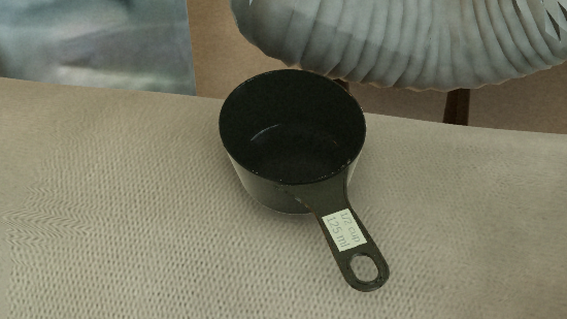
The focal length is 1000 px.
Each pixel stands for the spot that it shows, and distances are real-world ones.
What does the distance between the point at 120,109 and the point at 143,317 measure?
0.515 ft

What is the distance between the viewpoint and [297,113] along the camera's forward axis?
61.0 cm

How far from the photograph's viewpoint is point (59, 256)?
56.9cm

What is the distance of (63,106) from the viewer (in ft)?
2.146

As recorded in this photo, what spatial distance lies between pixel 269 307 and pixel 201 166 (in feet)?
0.336

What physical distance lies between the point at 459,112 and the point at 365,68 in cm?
38.5

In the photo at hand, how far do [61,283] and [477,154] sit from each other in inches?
10.16

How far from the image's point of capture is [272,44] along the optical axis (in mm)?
975

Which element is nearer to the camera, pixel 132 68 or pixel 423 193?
pixel 423 193

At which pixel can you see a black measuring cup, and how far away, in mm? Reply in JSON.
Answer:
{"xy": [272, 133], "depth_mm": 612}

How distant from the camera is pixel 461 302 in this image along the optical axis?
20.97 inches

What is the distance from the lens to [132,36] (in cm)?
90.5

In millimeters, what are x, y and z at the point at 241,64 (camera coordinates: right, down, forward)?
(-75, -171, 1795)

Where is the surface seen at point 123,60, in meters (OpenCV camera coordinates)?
(-0.148, -0.091, 0.919)

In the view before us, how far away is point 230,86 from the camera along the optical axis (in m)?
1.750

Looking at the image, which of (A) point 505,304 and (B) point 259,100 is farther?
(B) point 259,100

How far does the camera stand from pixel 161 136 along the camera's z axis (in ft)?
2.040

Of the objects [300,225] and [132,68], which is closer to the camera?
[300,225]
